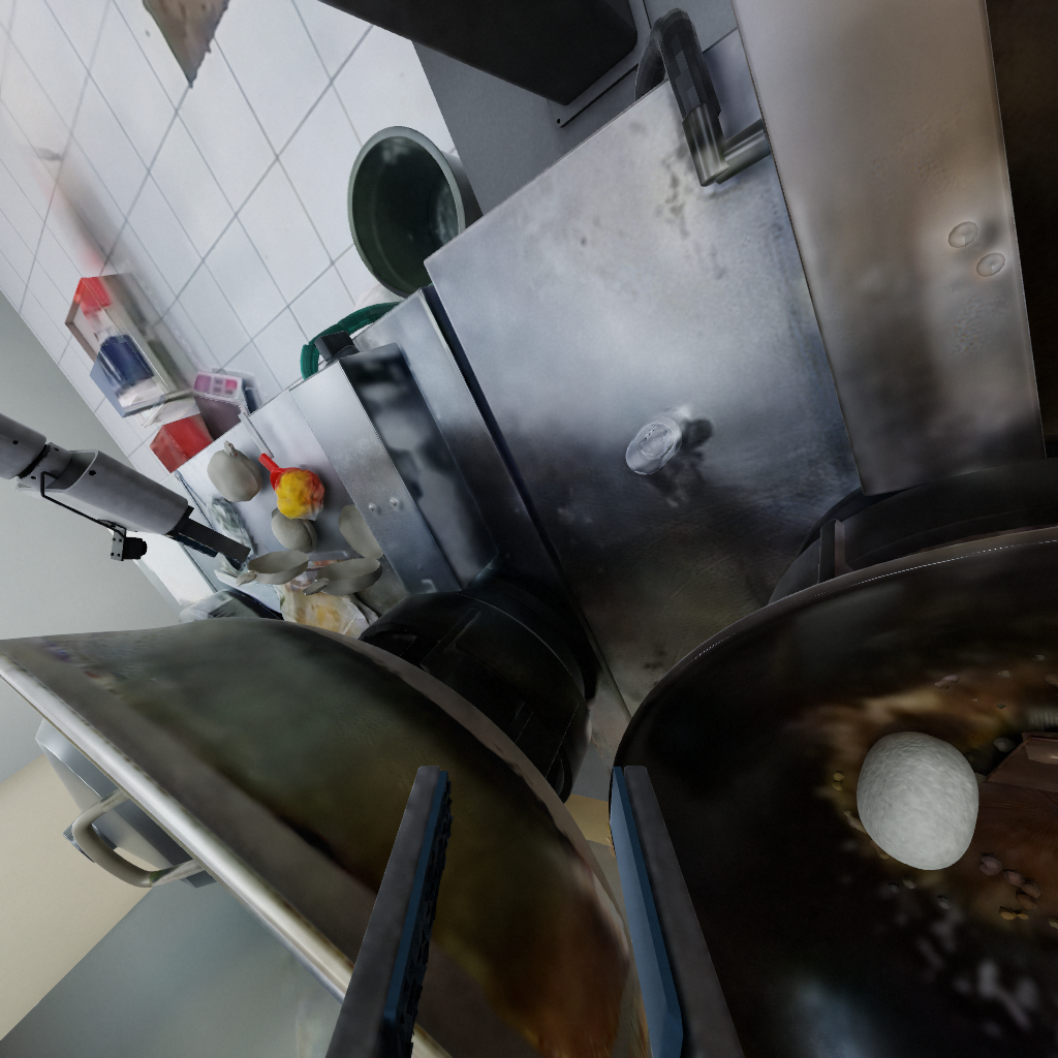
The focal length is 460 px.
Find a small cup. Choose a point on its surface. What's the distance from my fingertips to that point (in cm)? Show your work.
Where the fingertips would meet: pixel (532, 794), depth ≈ 12.9 cm
Small cup: pixel (650, 445), depth ≈ 36.8 cm
Ahead = object depth - fingertip depth = 36.8 - 12.9 = 23.9 cm
Right of the fingertips ≈ 9.6 cm
Down from the fingertips ≈ -14.1 cm
Distance = √(ahead² + right² + down²) = √(23.9² + 9.6² + (-14.1)²) = 29.4 cm
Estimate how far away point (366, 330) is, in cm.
45.5
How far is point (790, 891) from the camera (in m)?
0.28
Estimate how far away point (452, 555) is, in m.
0.46
